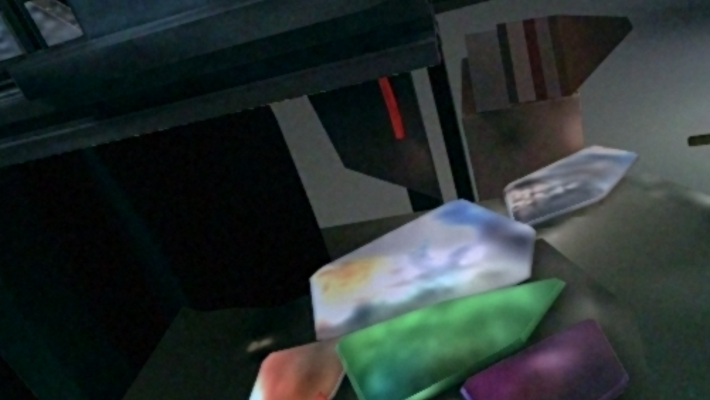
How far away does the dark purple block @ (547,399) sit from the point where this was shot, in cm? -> 18.8
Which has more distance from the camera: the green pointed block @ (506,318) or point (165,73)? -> green pointed block @ (506,318)
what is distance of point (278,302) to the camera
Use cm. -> 49.9
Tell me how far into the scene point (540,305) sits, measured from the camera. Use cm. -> 23.4
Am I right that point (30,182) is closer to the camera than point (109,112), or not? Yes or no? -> No.
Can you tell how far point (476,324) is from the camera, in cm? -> 22.7
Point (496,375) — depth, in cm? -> 20.7
